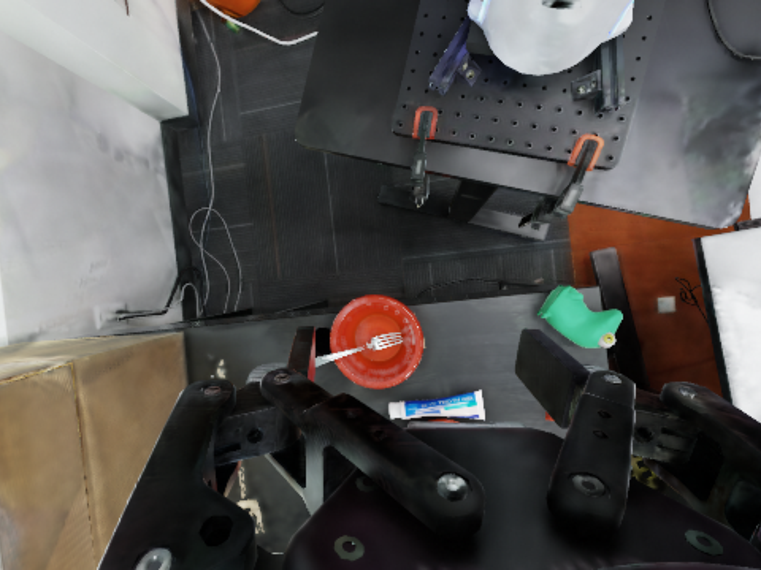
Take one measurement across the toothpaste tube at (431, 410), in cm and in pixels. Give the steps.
Physical size ≈ 15.3 cm
Edge pixels: (401, 415), (483, 404)
Apparent size = √((483 − 401)² + (415 − 404)²) = 83 px
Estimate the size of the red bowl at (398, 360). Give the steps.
Physical size ≈ 17.7 cm
Edge pixels: (376, 294), (376, 389)
Apparent size = 389 − 294 = 95 px
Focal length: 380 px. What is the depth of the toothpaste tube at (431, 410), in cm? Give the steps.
Distance = focal length × physical size / apparent size = 380 × 15.3 / 83 = 70.0 cm
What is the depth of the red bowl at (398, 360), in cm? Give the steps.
Distance = focal length × physical size / apparent size = 380 × 17.7 / 95 = 70.8 cm
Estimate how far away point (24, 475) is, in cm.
47.3
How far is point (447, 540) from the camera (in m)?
0.066
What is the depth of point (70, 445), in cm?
54.3
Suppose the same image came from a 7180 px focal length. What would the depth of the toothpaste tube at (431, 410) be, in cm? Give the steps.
Distance = focal length × physical size / apparent size = 7180 × 15.3 / 83 = 1323.5 cm
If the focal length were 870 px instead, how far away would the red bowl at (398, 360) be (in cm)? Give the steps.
Distance = focal length × physical size / apparent size = 870 × 17.7 / 95 = 162.1 cm
